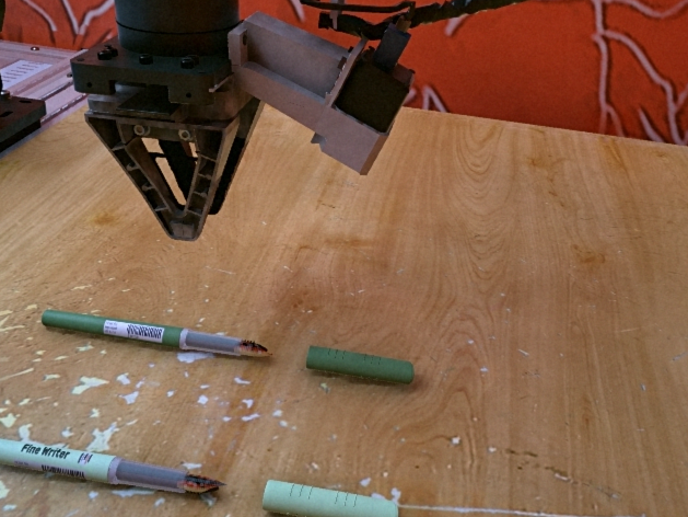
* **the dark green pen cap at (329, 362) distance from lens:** 0.41m
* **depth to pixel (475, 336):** 0.46m
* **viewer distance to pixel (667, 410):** 0.42m
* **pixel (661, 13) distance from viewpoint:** 0.79m
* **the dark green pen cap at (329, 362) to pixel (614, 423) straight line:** 0.15m
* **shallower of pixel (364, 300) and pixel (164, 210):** pixel (164, 210)
